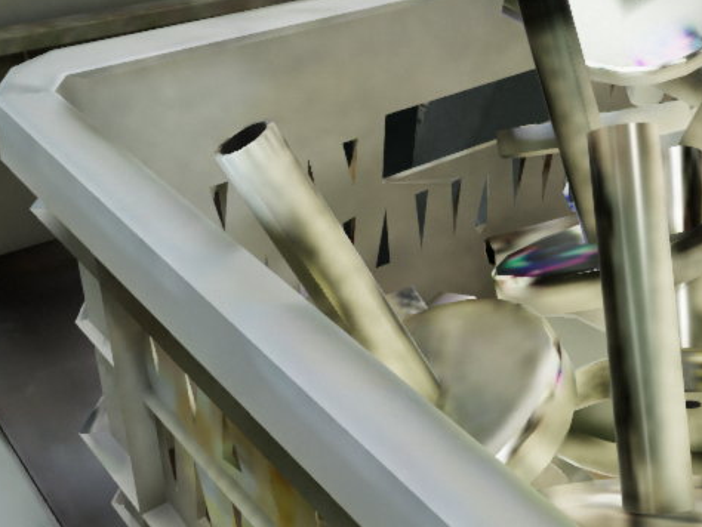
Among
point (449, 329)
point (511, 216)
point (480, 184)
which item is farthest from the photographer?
point (511, 216)

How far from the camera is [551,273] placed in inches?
8.97

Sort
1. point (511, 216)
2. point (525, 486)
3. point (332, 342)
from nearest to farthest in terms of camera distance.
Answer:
point (525, 486) < point (332, 342) < point (511, 216)

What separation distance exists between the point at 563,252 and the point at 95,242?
0.119 m

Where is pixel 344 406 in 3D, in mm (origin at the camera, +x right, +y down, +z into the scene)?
(-1, 21, 140)

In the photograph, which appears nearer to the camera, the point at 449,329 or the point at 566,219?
the point at 449,329

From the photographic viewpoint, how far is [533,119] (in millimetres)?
1189

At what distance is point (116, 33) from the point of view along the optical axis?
615 millimetres

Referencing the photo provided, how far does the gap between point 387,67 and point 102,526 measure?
0.293 meters

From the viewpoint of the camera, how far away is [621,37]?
26.6 centimetres

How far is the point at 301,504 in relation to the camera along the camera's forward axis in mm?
187

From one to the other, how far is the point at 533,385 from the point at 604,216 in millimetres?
38

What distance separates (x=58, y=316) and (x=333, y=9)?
0.396 metres

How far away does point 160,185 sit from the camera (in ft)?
0.625

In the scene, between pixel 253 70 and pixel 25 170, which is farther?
pixel 253 70

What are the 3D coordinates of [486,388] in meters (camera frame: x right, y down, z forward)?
(0.027, 0.025, 0.189)

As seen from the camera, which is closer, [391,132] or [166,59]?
[166,59]

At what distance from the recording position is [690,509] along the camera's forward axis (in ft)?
0.519

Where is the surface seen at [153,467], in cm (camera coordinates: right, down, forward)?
(-5.2, 5.4, 25.2)

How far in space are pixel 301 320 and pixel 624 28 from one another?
0.159 meters

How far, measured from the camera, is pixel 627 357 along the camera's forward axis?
0.160 metres

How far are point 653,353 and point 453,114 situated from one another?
40.02 inches

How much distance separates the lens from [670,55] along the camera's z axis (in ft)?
0.854
